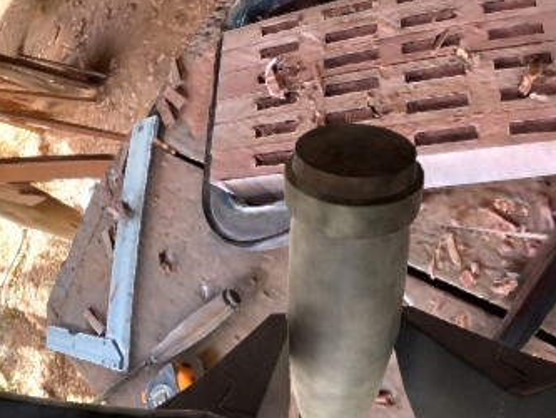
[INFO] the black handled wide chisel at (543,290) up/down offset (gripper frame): Down by 7.4 centimetres
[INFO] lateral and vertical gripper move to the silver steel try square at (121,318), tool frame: Left by 19.4 centimetres, down by 18.3 centimetres
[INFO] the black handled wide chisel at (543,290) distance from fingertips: 25.4 centimetres
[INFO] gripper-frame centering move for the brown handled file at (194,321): Left by 9.5 centimetres, down by 15.1 centimetres
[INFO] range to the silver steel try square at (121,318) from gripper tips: 43.5 centimetres
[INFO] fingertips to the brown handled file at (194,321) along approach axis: 28.5 centimetres
